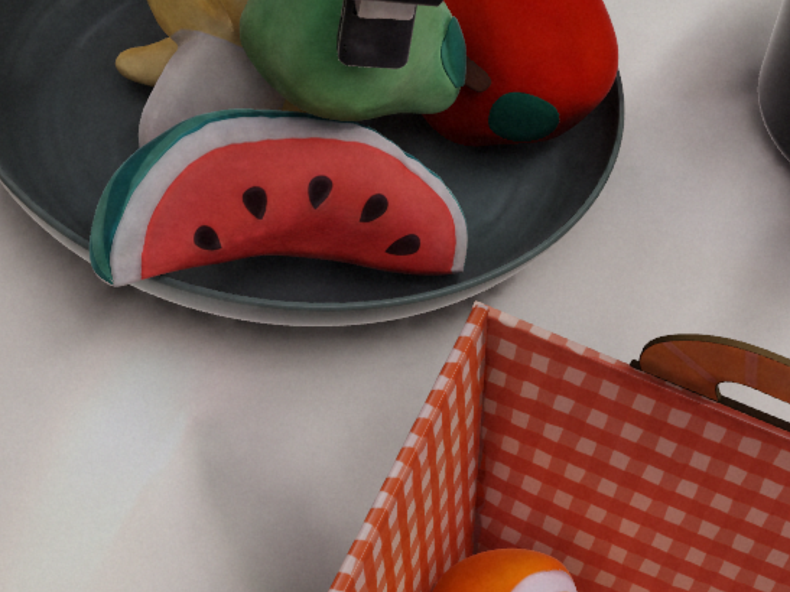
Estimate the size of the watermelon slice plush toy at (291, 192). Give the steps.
Real size ≈ 12.2 cm
Edge pixels: (99, 200), (448, 187)
Size in pixels = sqrt((448 - 99)^2 + (200 - 187)^2) = 349 px
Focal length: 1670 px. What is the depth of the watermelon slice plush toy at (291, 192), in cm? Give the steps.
Depth = focal length * real size / size in pixels = 1670 * 12.2 / 349 = 58.4 cm
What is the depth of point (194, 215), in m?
0.536
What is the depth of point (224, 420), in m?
0.555
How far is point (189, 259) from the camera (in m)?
0.541
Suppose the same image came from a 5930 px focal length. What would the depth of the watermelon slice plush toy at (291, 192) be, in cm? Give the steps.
Depth = focal length * real size / size in pixels = 5930 * 12.2 / 349 = 207.3 cm
